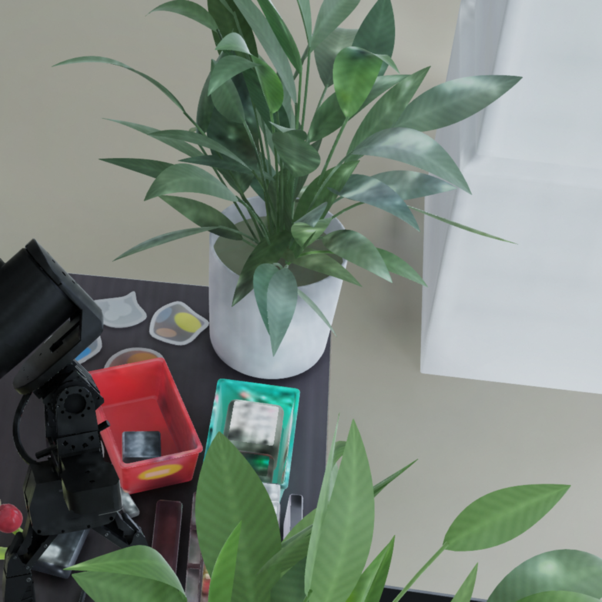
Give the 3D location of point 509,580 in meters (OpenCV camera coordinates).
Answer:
(0.162, 0.218, 1.386)

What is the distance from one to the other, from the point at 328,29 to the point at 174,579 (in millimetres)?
910

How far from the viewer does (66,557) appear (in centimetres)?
182.4

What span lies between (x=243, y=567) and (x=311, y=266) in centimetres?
62.7

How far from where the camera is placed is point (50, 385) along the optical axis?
1.65m

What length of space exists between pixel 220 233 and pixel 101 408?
9.35 inches

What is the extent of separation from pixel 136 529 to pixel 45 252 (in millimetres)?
286

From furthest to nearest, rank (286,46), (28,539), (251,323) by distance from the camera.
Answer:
(251,323), (286,46), (28,539)

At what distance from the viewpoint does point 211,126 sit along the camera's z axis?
75.72 inches

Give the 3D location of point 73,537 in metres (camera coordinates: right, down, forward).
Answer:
(-0.236, 0.245, 1.844)

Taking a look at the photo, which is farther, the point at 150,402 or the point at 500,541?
the point at 150,402

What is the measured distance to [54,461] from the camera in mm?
1667

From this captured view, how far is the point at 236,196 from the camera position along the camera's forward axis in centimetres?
186.7

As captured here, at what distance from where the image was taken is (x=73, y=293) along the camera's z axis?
1619 millimetres

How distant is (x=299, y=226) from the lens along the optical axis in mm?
1891

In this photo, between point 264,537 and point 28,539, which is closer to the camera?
point 264,537

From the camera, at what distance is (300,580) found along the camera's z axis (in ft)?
4.43
